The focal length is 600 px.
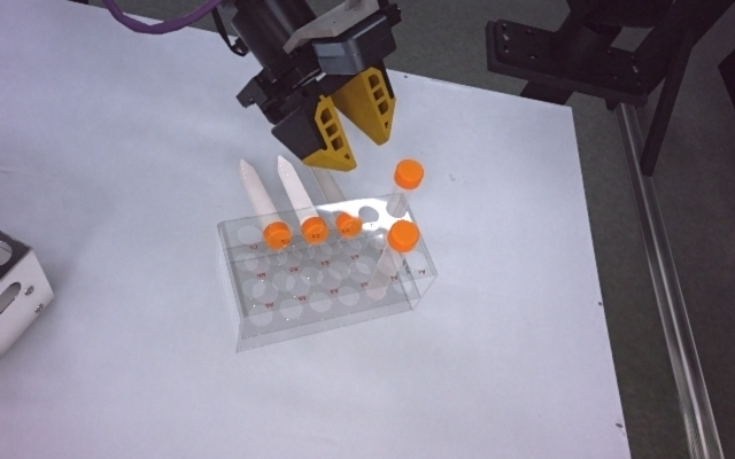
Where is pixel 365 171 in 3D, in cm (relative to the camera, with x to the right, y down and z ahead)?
(-0.2, -5.7, 58.7)

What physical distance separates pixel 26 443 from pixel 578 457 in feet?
1.351

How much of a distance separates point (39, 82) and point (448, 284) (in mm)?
421

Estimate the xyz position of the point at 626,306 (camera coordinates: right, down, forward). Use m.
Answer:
(0.617, 0.185, 1.419)

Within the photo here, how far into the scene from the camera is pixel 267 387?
1.503 ft

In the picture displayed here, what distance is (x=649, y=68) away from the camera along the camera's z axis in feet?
5.304

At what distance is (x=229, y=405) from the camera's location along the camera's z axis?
444mm

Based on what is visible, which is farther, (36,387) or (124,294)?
(124,294)

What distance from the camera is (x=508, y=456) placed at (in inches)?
18.62

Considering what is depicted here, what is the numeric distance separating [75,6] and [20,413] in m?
0.409

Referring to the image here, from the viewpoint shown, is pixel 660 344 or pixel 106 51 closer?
pixel 106 51

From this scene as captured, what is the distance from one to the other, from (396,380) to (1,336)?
0.291 metres

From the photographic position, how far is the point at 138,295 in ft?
1.549

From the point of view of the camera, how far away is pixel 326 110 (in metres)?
0.443

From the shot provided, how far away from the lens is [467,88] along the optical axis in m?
0.676

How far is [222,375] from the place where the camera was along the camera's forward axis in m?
0.455

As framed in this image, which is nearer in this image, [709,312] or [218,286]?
[218,286]
